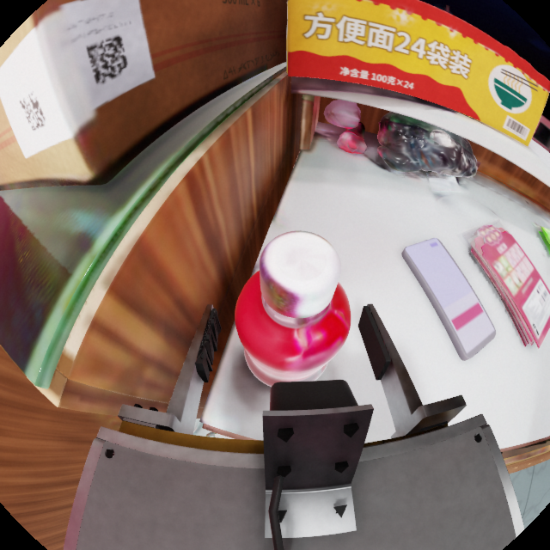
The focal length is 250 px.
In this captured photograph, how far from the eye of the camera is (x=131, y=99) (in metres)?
0.108

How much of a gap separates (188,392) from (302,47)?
35.8cm

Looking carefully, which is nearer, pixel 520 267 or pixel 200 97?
pixel 200 97

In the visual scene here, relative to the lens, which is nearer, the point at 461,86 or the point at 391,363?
the point at 391,363

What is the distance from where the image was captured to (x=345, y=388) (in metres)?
0.063

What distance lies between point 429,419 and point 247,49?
363 millimetres

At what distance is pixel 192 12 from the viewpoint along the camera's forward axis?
0.343ft

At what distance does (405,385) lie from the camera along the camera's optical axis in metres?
0.100

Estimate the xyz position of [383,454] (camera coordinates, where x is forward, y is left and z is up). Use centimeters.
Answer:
(6.5, -3.8, -6.3)

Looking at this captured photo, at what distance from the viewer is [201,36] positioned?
13.0 centimetres

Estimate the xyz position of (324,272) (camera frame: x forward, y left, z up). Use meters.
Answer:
(0.098, -0.020, 0.001)

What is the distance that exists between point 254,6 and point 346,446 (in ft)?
1.257

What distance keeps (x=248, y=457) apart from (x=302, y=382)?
0.113ft

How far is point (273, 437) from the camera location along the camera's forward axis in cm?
5.2

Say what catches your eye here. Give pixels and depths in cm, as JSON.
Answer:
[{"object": "phone", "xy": [461, 303], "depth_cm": 23.0}, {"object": "pink lumps", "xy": [354, 137], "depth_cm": 38.3}, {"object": "yellow red cardboard box", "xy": [430, 61], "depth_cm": 18.9}, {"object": "red card packet", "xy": [515, 259], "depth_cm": 25.7}]

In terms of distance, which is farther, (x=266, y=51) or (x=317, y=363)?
(x=266, y=51)

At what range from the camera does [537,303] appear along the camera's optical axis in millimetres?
215

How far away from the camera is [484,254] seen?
10.24 inches
